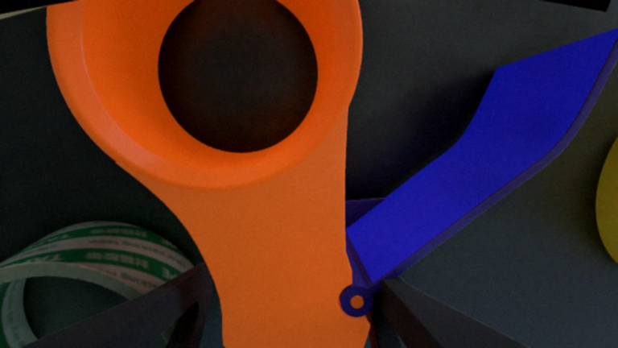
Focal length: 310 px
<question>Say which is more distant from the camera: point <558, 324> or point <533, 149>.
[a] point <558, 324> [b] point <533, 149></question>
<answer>[a]</answer>
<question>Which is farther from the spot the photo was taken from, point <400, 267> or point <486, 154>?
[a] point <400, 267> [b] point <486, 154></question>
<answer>[b]</answer>
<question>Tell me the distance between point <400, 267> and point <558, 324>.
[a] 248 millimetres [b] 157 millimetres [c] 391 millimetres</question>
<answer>[b]</answer>
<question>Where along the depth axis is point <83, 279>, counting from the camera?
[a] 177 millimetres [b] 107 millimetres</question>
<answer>[b]</answer>
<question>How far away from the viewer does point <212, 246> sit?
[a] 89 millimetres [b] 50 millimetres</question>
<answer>[a]</answer>
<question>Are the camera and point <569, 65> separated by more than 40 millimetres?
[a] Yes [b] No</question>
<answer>[a]</answer>
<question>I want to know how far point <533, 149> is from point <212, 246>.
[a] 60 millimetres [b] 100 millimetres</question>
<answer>[b]</answer>
